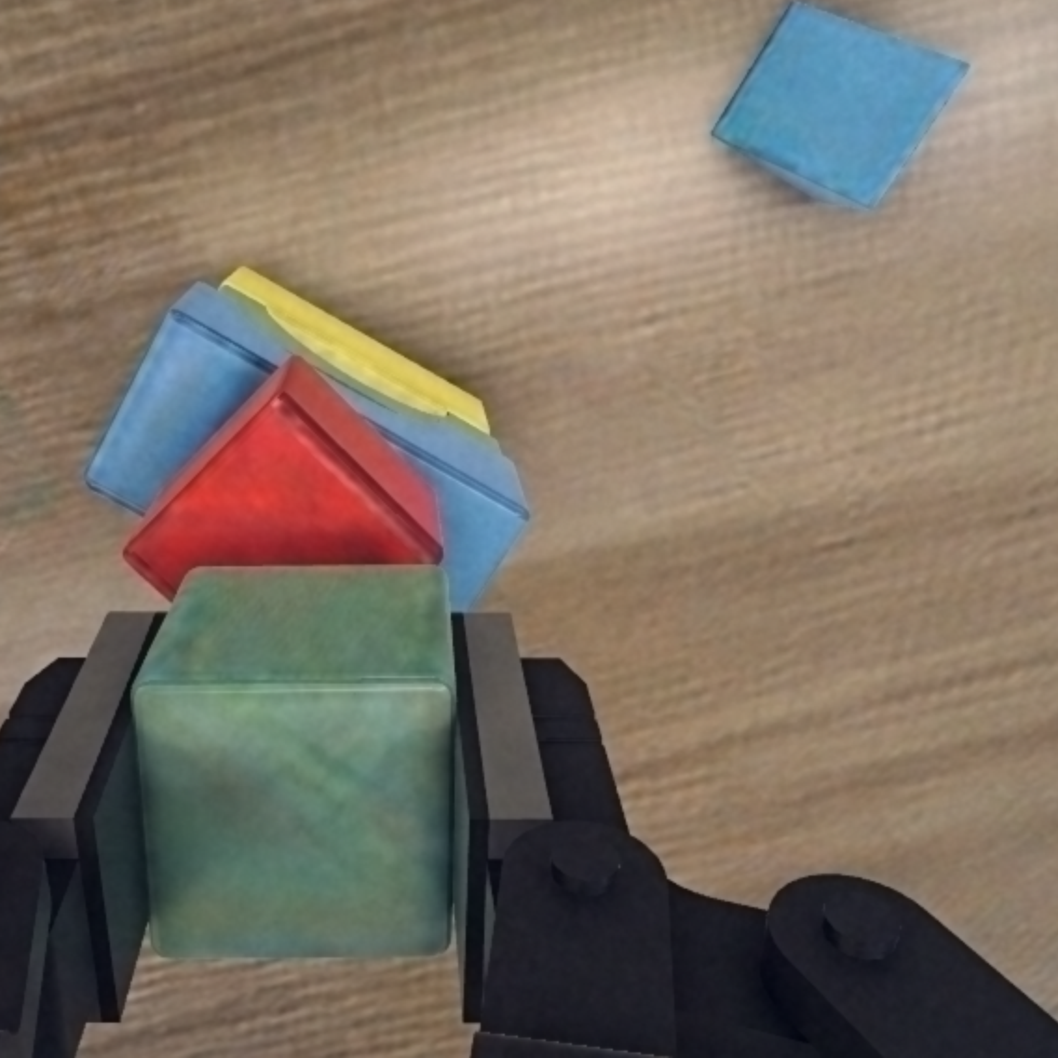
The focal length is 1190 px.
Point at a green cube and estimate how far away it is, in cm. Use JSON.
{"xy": [326, 798], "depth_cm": 11.0}
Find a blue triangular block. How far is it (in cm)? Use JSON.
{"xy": [831, 110], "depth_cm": 22.9}
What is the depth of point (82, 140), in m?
0.246
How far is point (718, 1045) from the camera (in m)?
0.082
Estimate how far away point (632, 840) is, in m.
0.090
